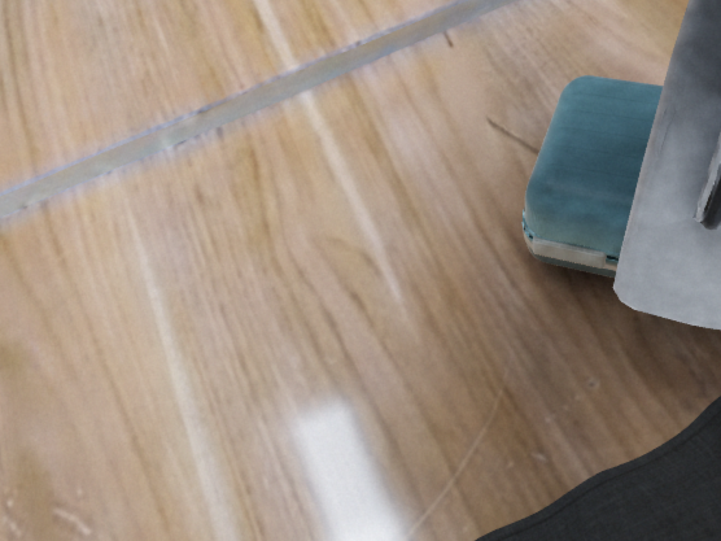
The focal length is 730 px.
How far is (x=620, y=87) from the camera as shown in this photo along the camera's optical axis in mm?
303

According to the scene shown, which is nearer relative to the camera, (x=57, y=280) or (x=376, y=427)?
(x=376, y=427)

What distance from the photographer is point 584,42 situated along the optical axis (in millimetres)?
387

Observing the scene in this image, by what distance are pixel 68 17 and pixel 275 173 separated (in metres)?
0.205

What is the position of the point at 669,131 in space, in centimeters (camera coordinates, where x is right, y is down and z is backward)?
(6.6, -2.9, -15.4)

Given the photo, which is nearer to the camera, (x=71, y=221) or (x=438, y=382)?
(x=438, y=382)

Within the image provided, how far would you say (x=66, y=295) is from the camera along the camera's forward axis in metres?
0.376

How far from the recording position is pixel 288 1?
1.495ft

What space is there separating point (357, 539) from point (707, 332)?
0.540 feet

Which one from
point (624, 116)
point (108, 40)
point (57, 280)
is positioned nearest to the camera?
point (624, 116)

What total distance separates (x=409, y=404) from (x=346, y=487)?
0.043 meters

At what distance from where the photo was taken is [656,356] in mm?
288

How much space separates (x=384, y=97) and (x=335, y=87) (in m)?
0.030

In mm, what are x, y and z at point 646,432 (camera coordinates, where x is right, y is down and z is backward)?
(112, 63, -273)

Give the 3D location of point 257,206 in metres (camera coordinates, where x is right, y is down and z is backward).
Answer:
(-0.050, -0.031, -0.378)

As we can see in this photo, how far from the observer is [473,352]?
309 millimetres

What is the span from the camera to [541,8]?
40.7 centimetres

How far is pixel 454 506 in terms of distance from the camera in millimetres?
276

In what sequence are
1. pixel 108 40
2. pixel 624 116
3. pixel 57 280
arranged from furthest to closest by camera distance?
1. pixel 108 40
2. pixel 57 280
3. pixel 624 116

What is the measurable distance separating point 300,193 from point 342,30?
4.48 inches

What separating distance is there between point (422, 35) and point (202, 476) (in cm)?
26.1

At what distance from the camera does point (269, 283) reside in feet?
1.155
